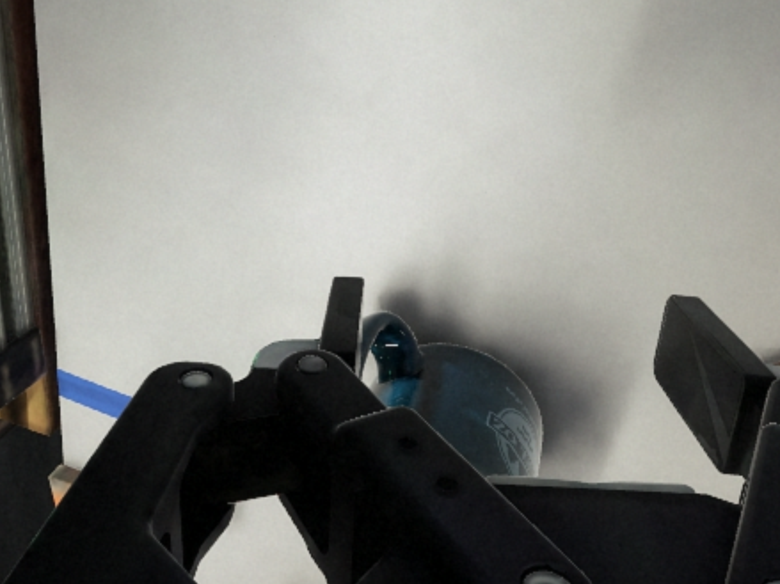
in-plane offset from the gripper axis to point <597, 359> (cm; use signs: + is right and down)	[7, 10]
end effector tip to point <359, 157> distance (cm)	18
